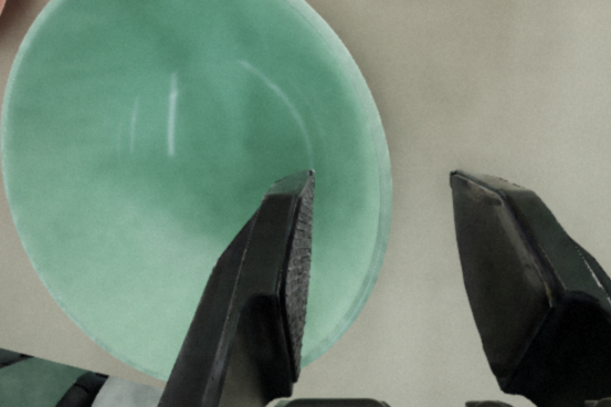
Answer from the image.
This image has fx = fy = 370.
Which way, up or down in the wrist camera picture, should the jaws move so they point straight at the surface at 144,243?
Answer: down
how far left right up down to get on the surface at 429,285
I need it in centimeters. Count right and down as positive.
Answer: (+2.6, +6.4)
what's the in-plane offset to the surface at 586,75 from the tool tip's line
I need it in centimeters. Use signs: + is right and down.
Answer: (+7.4, -1.9)
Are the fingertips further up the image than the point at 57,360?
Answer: yes
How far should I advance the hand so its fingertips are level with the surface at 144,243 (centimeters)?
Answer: 2.5
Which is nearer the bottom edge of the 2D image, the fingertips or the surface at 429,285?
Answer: the surface at 429,285
